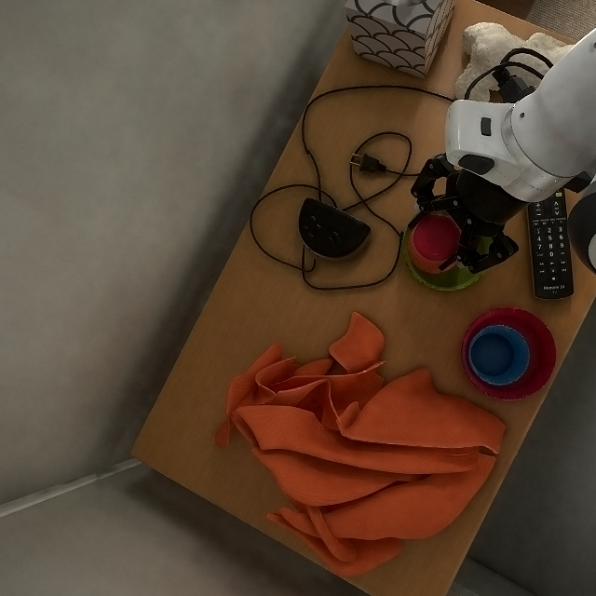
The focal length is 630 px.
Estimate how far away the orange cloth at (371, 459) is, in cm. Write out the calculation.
True size ≈ 31.6 cm
Edge pixels: (254, 363), (449, 523)
Size in pixels = sqrt((449 - 254)^2 + (523 - 363)^2) = 252 px
Depth = focal length * true size / size in pixels = 630 * 31.6 / 252 = 79.0 cm
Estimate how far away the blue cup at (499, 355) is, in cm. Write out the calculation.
True size ≈ 7.4 cm
Edge pixels: (477, 333), (520, 376)
Size in pixels = sqrt((520 - 477)^2 + (376 - 333)^2) = 61 px
Depth = focal length * true size / size in pixels = 630 * 7.4 / 61 = 76.4 cm
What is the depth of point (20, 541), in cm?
71.3
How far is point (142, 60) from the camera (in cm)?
59.9
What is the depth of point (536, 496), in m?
1.055
